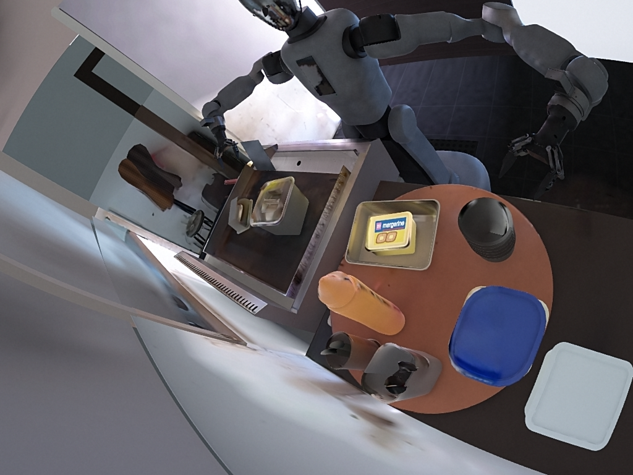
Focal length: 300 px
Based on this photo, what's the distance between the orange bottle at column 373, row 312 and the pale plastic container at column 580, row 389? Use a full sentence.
As the crow flies, the orange bottle at column 373, row 312 to the pale plastic container at column 580, row 389 is 43.4cm.
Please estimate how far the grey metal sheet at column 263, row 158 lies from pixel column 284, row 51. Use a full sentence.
From the grey metal sheet at column 263, row 158 to pixel column 284, row 51 it is 47.4cm.
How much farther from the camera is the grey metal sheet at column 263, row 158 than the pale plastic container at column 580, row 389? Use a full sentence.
The depth of the grey metal sheet at column 263, row 158 exceeds that of the pale plastic container at column 580, row 389 by 87.1cm.
